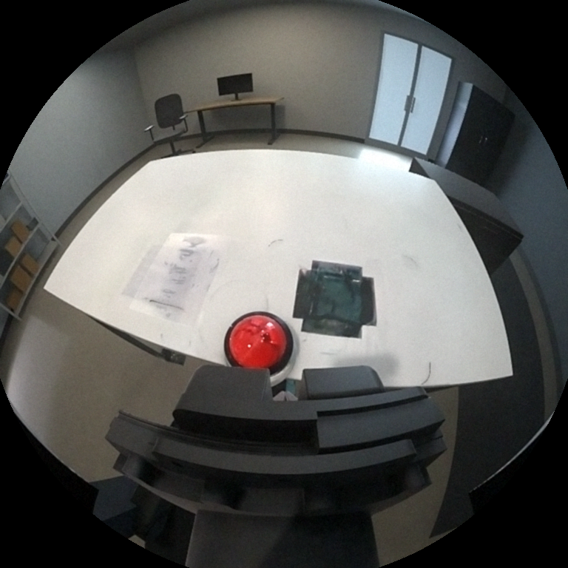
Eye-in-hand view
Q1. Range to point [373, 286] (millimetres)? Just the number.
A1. 377

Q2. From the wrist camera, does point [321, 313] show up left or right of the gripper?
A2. right

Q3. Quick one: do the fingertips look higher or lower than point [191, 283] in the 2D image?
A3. lower

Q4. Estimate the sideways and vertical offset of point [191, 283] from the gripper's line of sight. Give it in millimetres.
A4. left: 188 and up: 2

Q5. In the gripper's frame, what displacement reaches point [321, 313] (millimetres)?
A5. right: 62, down: 34 and forward: 205

